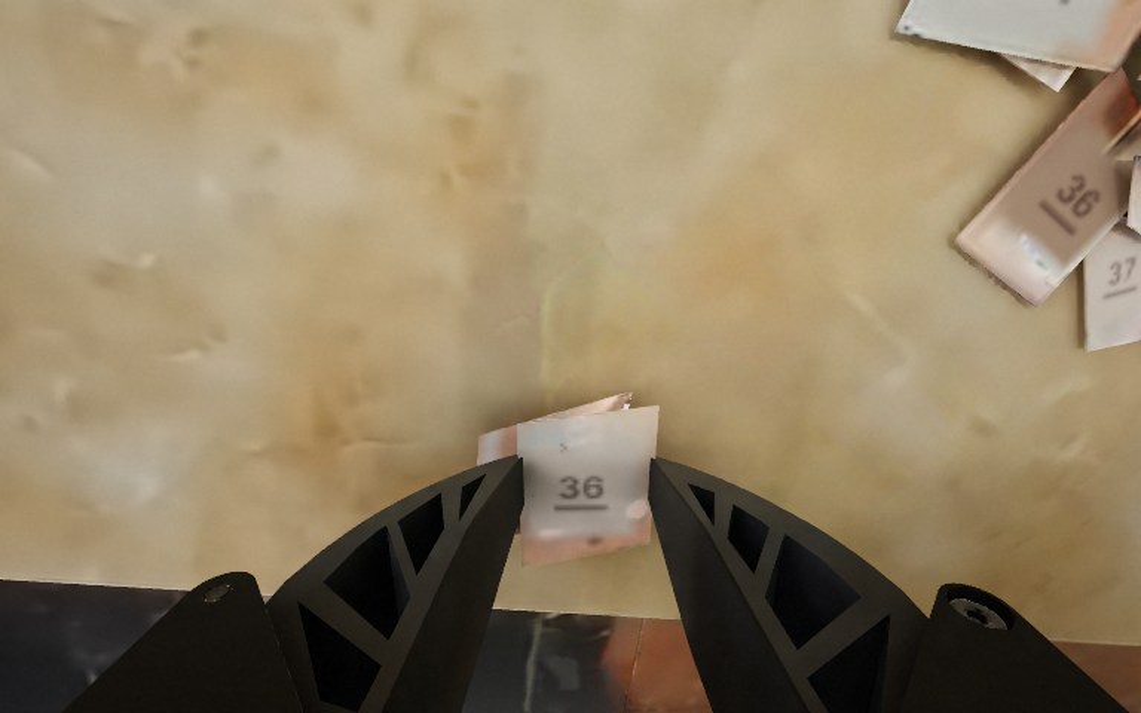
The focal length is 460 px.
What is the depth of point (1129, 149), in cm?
11.7
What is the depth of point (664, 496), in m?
0.097
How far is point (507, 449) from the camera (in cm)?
13.2
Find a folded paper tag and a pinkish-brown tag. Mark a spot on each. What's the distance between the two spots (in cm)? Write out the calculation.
Folded paper tag: at (562, 479), depth ≈ 11.2 cm
Pinkish-brown tag: at (1103, 131), depth ≈ 11.5 cm
Gap in the image plane ≈ 16.1 cm
Depth gap = 11.5 − 11.2 = 0.3 cm
Total distance = √(gap in the image plane² + depth gap²) = √(16.1² + 0.3²) = 16.1 cm
